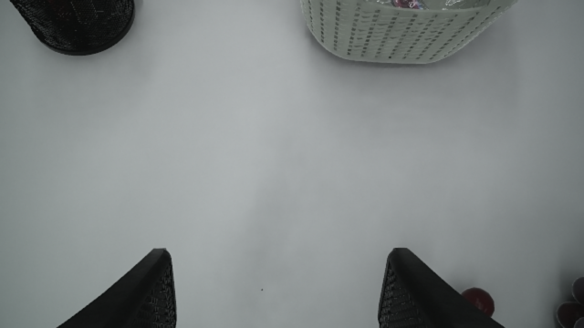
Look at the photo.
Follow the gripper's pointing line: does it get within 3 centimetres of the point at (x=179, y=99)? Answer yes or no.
No.
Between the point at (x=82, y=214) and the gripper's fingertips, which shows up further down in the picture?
The gripper's fingertips.
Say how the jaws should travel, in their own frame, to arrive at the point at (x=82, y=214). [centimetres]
13.5 centimetres left, 7.4 centimetres down, 17.7 centimetres forward.
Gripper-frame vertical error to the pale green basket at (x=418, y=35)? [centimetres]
4.1 centimetres up.
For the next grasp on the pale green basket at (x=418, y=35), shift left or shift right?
Right.
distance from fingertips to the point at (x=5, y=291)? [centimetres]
25.2 centimetres.
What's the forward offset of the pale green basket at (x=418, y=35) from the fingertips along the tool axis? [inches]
8.4 inches.
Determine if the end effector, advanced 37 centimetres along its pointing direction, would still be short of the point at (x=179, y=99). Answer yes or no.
No.
